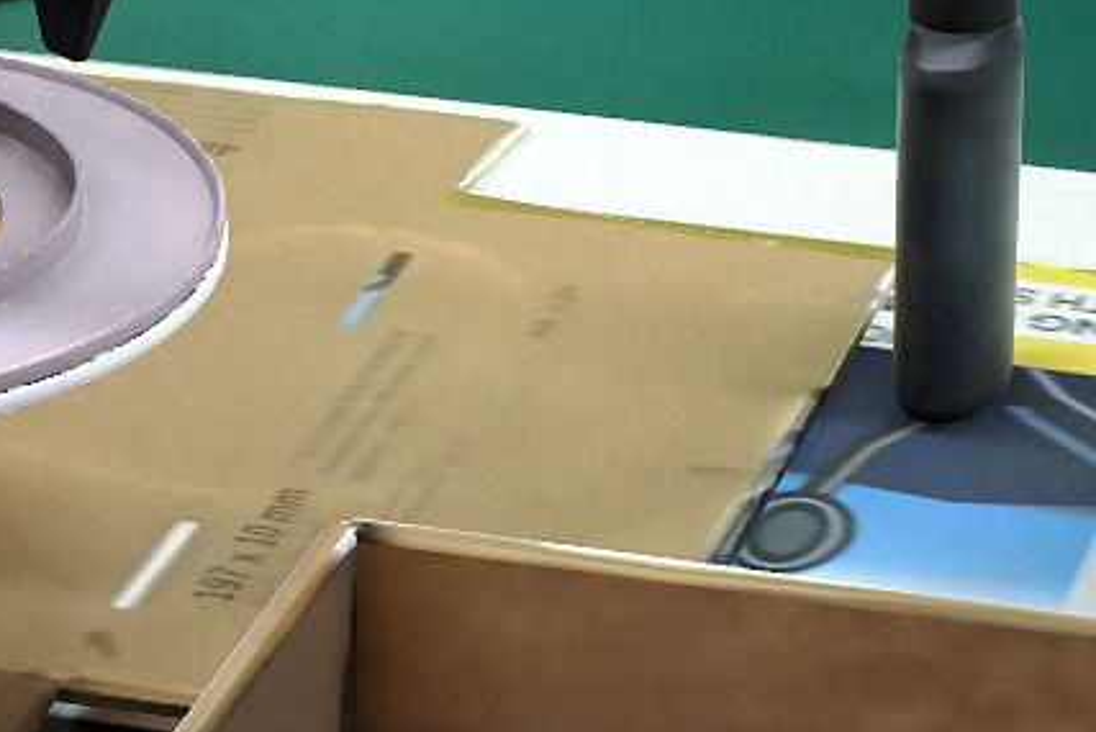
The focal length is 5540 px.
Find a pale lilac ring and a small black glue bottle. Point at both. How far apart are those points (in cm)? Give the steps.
Pale lilac ring: at (14, 322), depth ≈ 113.8 cm
Small black glue bottle: at (963, 301), depth ≈ 129.5 cm
Gap in the image plane ≈ 21.4 cm
Depth gap = 129.5 − 113.8 = 15.7 cm
Distance = √(gap in the image plane² + depth gap²) = √(21.4² + 15.7²) = 26.5 cm
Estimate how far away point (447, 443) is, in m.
1.299
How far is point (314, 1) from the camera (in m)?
1.588
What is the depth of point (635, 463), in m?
1.287
